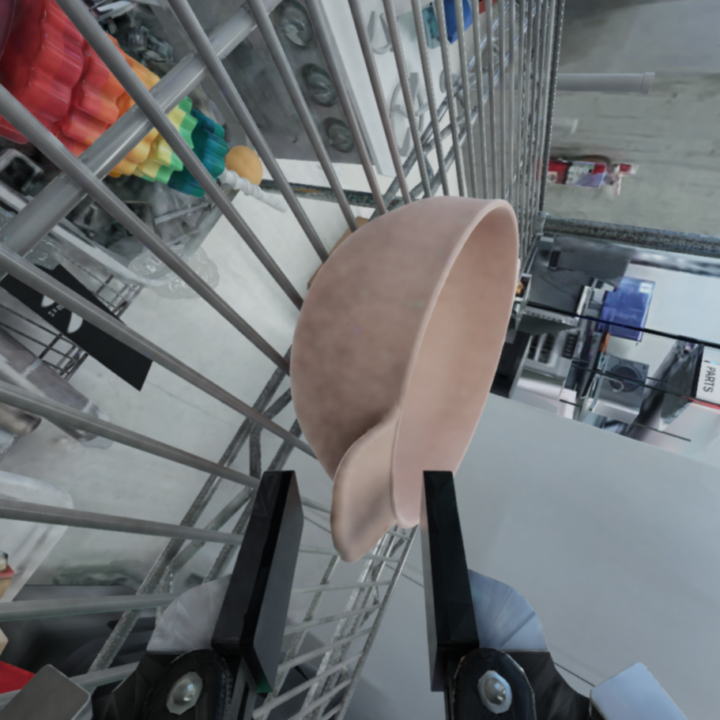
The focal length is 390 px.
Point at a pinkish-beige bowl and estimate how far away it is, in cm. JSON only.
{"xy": [382, 424], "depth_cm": 9.3}
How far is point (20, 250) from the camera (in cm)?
7.1
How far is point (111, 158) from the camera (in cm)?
7.9
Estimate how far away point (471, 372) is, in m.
0.203
